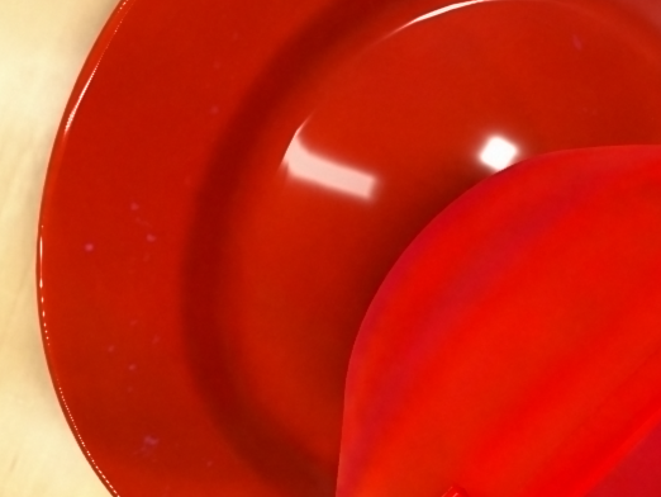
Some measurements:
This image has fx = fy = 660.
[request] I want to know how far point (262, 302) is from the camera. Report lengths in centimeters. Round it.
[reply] roughly 18 cm
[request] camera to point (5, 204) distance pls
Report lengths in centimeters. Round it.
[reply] roughly 15 cm
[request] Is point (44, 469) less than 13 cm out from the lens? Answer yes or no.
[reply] no
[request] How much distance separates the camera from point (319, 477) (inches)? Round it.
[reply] roughly 8 in
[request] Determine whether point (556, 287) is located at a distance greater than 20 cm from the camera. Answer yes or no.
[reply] no
